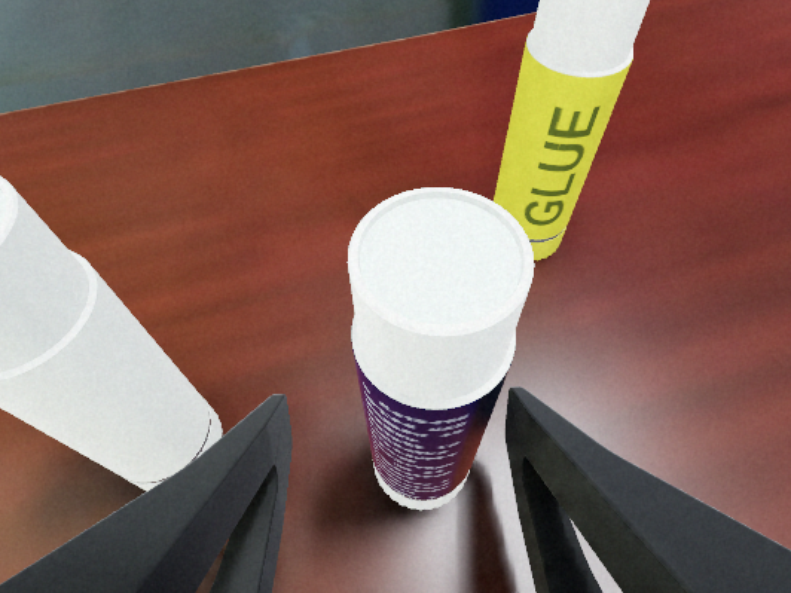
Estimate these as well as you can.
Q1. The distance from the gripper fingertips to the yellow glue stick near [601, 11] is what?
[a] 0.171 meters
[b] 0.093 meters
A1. b

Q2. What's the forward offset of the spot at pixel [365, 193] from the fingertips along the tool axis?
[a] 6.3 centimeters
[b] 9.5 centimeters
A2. b

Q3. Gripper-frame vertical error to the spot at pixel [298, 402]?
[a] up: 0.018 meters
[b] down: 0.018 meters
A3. b

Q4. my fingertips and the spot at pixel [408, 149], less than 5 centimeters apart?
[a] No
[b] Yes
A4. a

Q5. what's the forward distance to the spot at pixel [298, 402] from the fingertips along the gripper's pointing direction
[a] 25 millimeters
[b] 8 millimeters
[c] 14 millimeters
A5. a

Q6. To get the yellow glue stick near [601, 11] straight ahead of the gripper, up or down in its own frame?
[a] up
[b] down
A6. a

